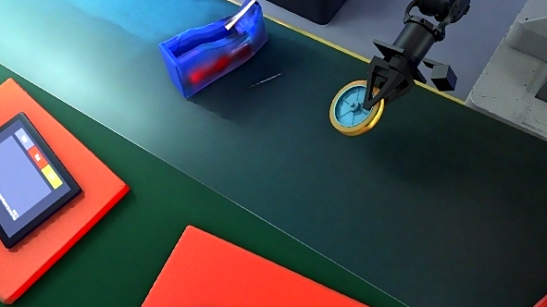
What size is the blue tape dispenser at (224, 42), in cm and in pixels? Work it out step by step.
True span ≈ 22.0 cm
Endpoints: (168, 73), (264, 21)
Span in the image = √((264 − 168)² + (73 − 21)²) = 109 px
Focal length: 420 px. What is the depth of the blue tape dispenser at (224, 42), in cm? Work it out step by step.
Distance from the camera = focal length × true span ÷ span in the image = 420 × 22.0 ÷ 109 = 84.8 cm
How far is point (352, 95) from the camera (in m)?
0.742
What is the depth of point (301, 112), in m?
0.826
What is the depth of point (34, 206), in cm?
77.4
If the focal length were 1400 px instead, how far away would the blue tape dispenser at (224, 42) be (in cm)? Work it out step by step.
Distance from the camera = focal length × true span ÷ span in the image = 1400 × 22.0 ÷ 109 = 282.6 cm
